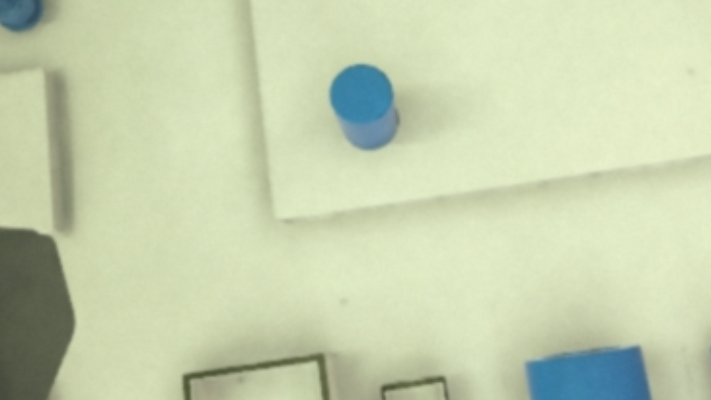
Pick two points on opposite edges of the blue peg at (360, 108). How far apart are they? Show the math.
Physical span ≈ 1.5 cm
Edges: (337, 116), (393, 97)
Apparent span = sqrt((393 - 337)^2 + (116 - 97)^2) = 59 px
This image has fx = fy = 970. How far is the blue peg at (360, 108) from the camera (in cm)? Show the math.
Depth = focal length * physical span / apparent span = 970 * 1.5 / 59 = 24.7 cm
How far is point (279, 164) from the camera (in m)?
0.283
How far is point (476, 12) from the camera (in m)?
0.294
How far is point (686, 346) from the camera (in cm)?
28.4
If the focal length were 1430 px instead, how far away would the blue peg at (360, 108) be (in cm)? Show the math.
Depth = focal length * physical span / apparent span = 1430 * 1.5 / 59 = 36.4 cm
